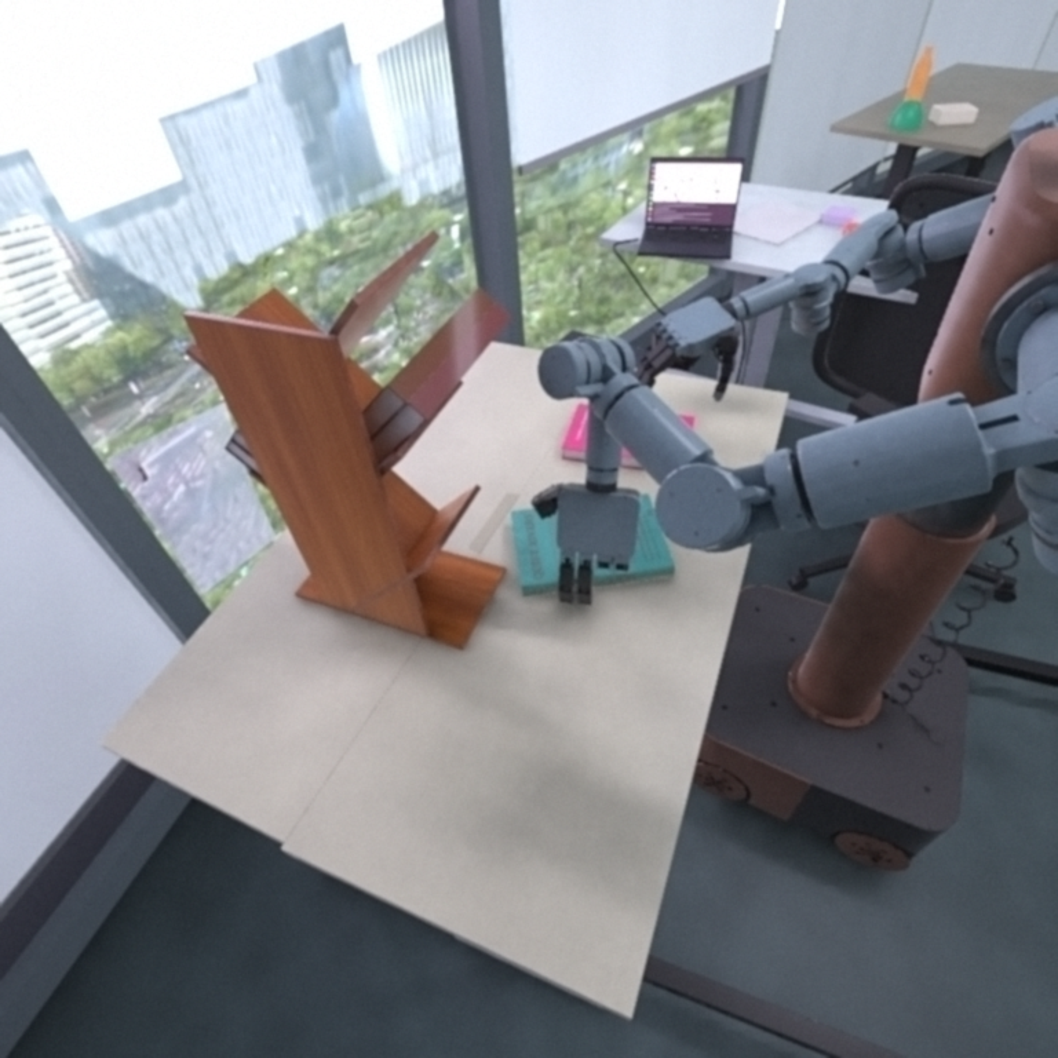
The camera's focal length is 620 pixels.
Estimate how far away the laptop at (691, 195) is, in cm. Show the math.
True size ≈ 30.7 cm
Endpoints: (683, 257), (697, 157)
Apparent size = √((697 - 683)² + (257 - 157)²) = 101 px
Depth = focal length · true size / apparent size = 620 · 30.7 / 101 = 188.5 cm
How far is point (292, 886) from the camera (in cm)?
145.9
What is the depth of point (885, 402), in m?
1.45
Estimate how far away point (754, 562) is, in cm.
203.9
